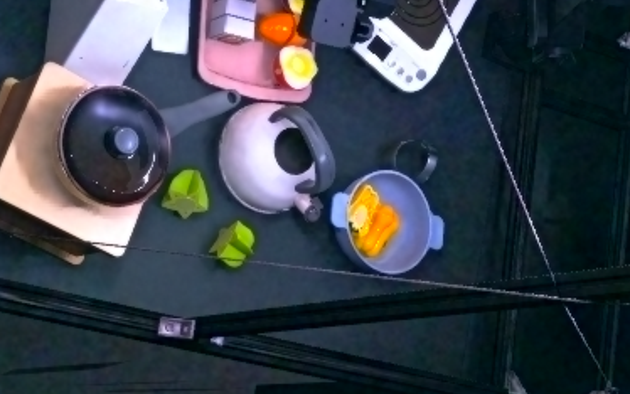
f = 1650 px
distance camera the blue bowl at (425, 224)
Answer in a sentence.
It's about 1.9 m away.
distance camera the toy saucepan at (179, 117)
Answer in a sentence.
It's about 1.6 m away.
distance camera the spot at (455, 122)
Answer in a sentence.
It's about 2.0 m away.
